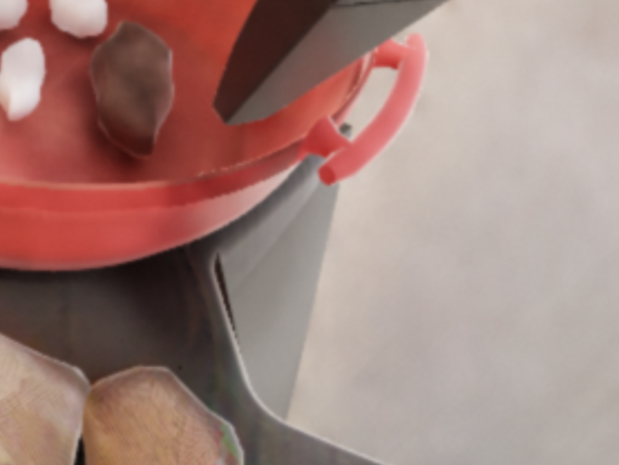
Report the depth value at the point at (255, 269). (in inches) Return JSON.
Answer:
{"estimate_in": 10.8}
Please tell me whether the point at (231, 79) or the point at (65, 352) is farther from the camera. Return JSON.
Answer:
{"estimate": "point at (65, 352)"}
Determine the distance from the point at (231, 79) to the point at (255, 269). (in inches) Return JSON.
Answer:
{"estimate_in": 4.7}
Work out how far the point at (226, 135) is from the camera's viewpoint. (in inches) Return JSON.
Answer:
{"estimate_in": 10.1}
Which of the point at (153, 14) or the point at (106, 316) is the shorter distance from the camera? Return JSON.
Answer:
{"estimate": "point at (106, 316)"}
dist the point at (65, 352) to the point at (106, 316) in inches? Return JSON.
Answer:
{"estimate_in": 0.5}
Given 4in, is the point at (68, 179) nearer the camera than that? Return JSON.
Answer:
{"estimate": false}
